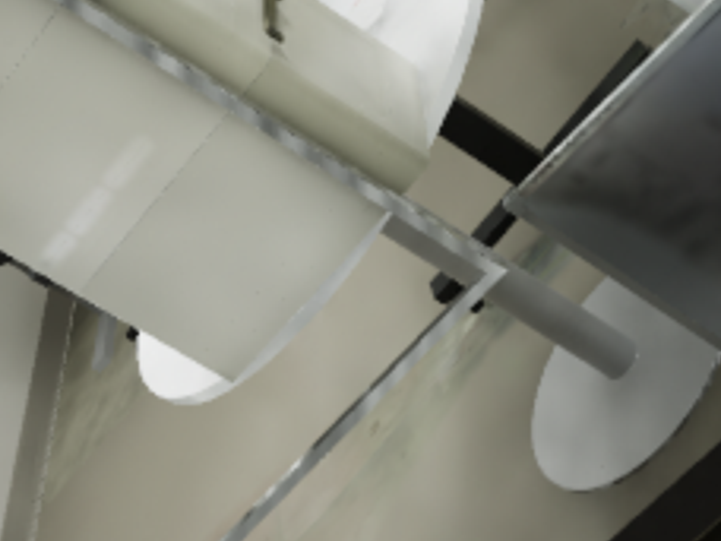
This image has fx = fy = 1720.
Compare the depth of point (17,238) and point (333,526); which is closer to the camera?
point (17,238)
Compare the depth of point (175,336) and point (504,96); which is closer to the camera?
point (175,336)
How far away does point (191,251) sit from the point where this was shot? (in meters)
2.39
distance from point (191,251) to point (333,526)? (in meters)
1.48
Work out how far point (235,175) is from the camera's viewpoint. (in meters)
2.32
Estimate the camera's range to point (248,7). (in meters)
2.30
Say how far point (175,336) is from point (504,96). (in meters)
1.85
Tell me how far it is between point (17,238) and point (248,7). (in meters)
0.45
